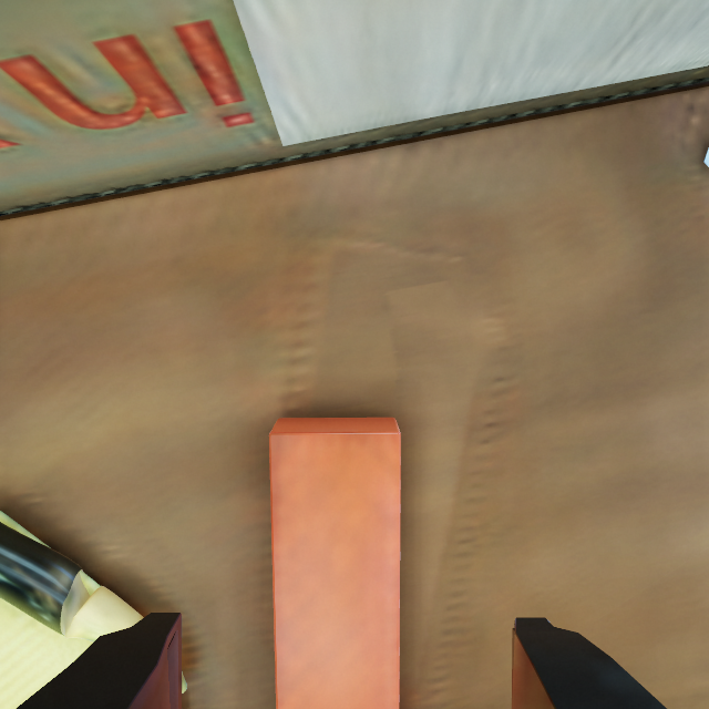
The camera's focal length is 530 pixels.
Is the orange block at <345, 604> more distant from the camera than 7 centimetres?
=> yep
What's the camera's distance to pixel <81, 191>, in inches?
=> around 4.7 inches
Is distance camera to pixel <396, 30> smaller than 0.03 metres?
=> nope
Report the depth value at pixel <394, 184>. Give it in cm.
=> around 11.9 centimetres
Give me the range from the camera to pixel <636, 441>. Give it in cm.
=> around 12.6 centimetres
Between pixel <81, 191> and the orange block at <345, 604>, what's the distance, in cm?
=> around 11.1 centimetres
